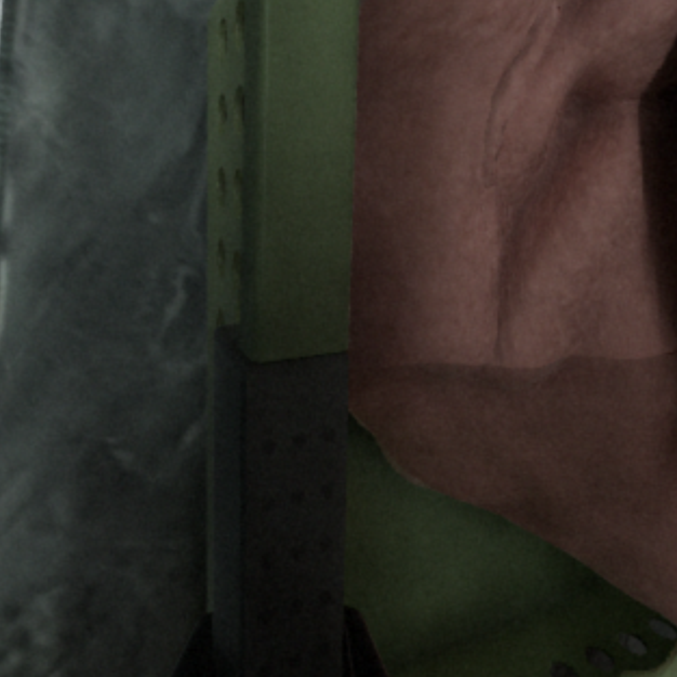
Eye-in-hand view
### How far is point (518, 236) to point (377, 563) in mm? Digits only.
125

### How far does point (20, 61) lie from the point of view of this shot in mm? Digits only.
107

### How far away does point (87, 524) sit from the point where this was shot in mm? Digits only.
151

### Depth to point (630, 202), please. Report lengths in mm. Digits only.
80

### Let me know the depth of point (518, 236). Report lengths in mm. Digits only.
90

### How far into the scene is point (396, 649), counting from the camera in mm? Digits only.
199

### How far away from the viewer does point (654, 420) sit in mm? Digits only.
103

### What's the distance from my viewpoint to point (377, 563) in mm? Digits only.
185

